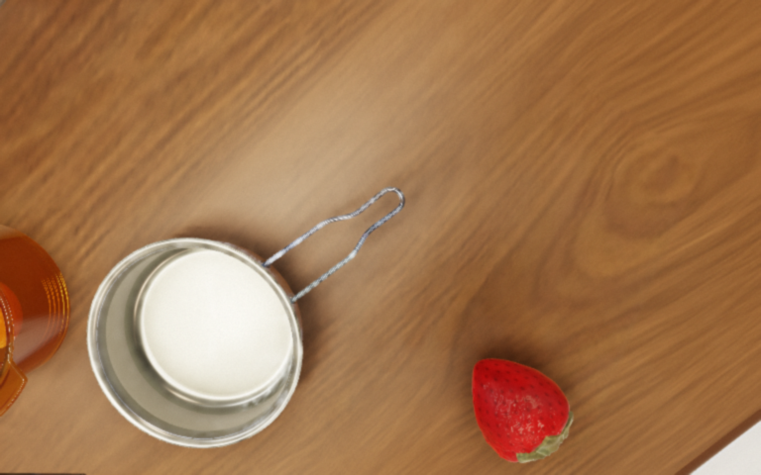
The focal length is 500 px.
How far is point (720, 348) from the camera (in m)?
0.232
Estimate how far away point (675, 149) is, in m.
0.220
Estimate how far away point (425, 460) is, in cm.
24.9
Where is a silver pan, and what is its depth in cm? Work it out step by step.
Location: (184, 308)
Opposite edges: (239, 246), (279, 414)
Size in pixels = sqrt((279 - 239)**2 + (414 - 246)**2) = 173 px
Real size ~ 7.7 cm
Distance from the camera = focal length * real size / size in pixels = 500 * 7.7 / 173 = 22.3 cm
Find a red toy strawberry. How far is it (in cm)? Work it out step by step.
Location: (530, 420)
Opposite edges: (478, 426), (558, 385)
Size in pixels = sqrt((558 - 478)**2 + (426 - 385)**2) = 90 px
Real size ~ 3.9 cm
Distance from the camera = focal length * real size / size in pixels = 500 * 3.9 / 90 = 21.7 cm
